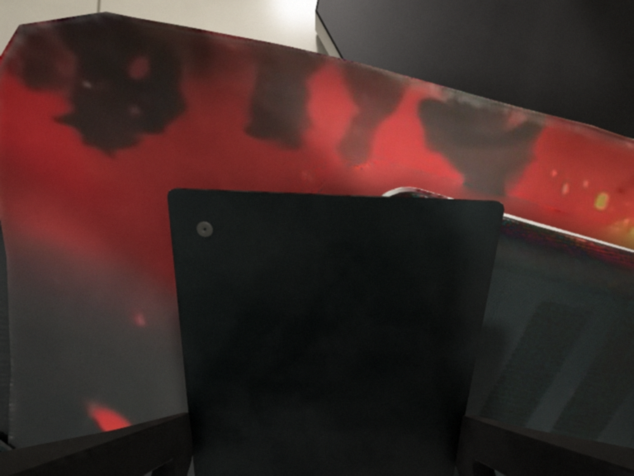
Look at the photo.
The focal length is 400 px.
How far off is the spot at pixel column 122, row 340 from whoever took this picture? About 172 mm
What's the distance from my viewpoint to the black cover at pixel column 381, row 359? About 106 mm
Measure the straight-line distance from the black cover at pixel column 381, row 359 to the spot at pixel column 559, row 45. About 675 mm
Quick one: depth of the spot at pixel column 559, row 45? About 593 mm
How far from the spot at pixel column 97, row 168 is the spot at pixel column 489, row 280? About 136 mm
